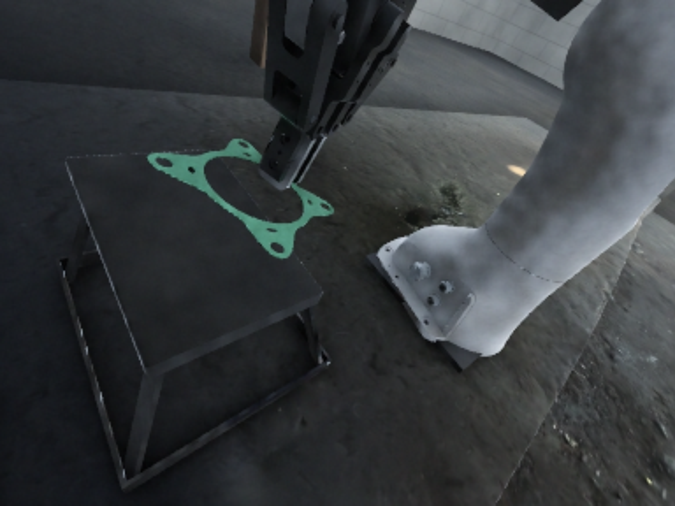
| farther target (the green gasket @ <261, 232>, the dark low stool @ <204, 257>) | The dark low stool. |
| straight-line distance pixel <317, 436> to pixel <308, 2> | 0.319 m. |
| pixel <292, 480> → the dark low stool @ <204, 257> length | 0.202 m. |
